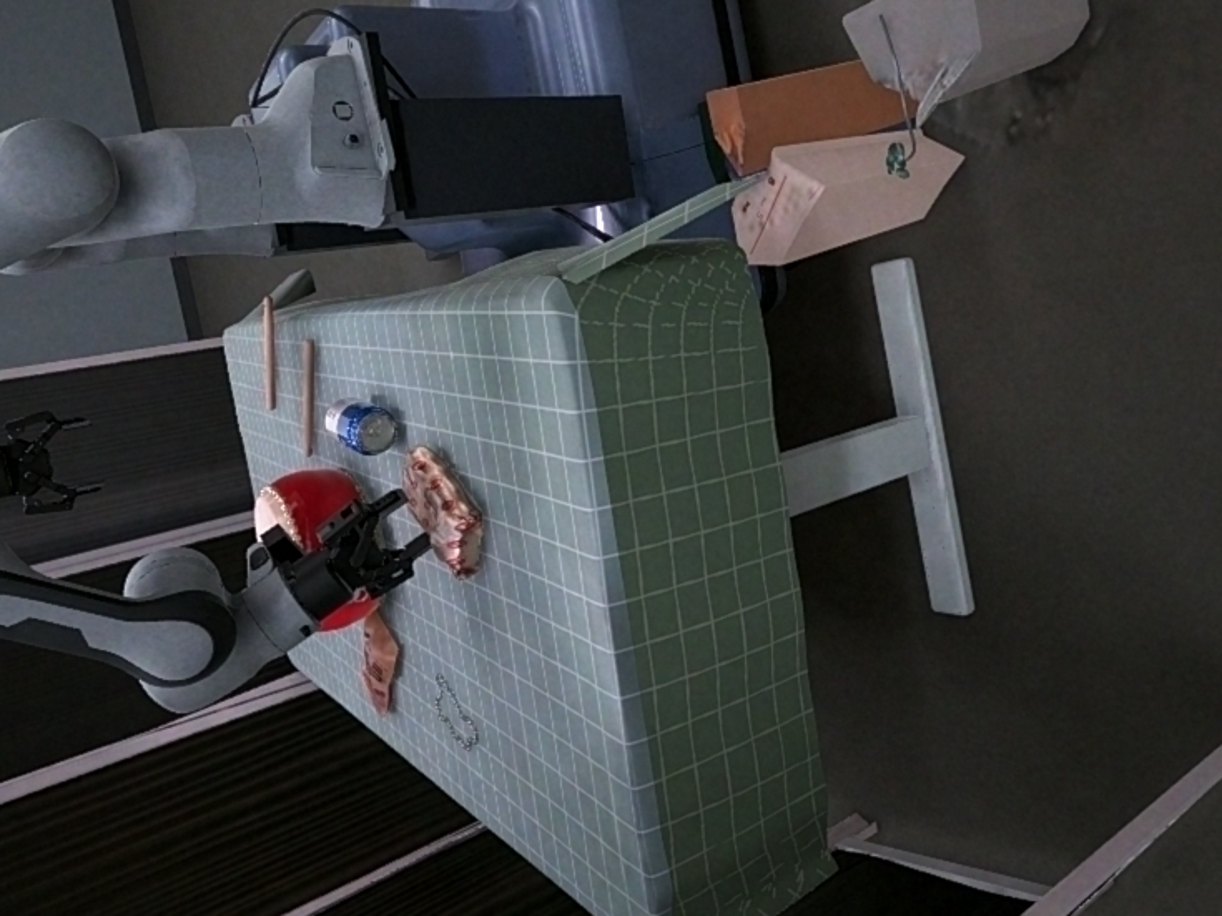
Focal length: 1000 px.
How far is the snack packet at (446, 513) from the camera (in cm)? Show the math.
Actual span ≈ 16.9 cm
Opposite edges: (409, 450), (479, 568)
Apparent span = √((479 − 409)² + (568 − 450)²) = 137 px
Distance from the camera = focal length × actual span ÷ apparent span = 1000 × 16.9 ÷ 137 = 123.4 cm
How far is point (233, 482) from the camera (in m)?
2.507
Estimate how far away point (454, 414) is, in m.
1.179
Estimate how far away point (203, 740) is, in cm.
198.2
